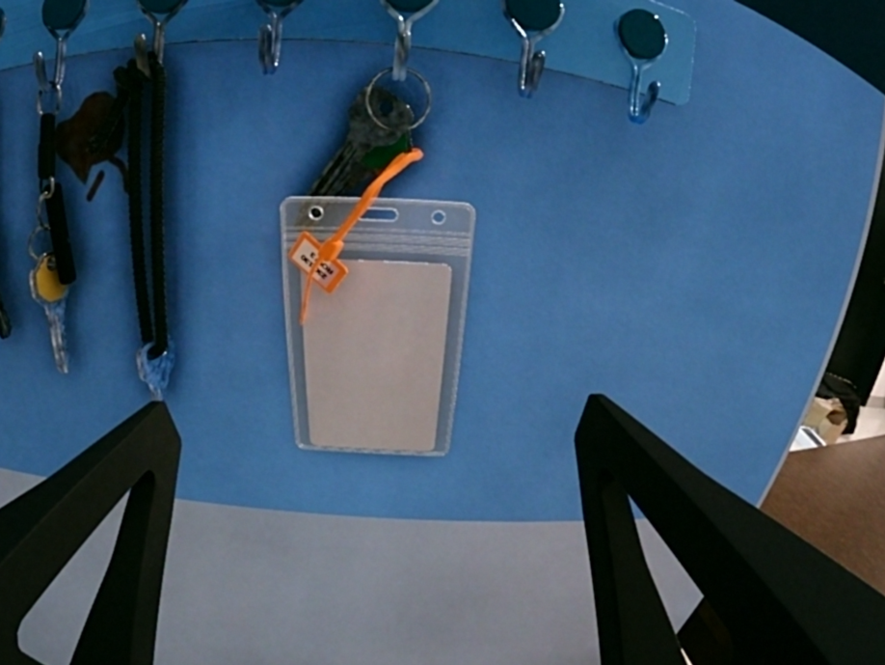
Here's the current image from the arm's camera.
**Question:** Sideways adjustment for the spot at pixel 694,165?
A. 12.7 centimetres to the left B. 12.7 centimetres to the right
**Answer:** B. 12.7 centimetres to the right

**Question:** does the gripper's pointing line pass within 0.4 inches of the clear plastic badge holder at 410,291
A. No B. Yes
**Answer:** A. No

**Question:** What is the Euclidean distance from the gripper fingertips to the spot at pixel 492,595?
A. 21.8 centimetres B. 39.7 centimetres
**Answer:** A. 21.8 centimetres

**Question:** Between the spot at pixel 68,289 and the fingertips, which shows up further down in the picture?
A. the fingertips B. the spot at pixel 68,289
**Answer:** A. the fingertips

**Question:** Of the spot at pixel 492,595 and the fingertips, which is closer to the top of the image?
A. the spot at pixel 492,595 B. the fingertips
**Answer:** B. the fingertips

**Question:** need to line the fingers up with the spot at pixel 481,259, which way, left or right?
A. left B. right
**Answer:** B. right

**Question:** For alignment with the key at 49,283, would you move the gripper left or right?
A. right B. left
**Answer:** B. left

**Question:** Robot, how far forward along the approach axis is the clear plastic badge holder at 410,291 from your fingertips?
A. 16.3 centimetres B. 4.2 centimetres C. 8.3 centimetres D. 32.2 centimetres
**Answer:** C. 8.3 centimetres

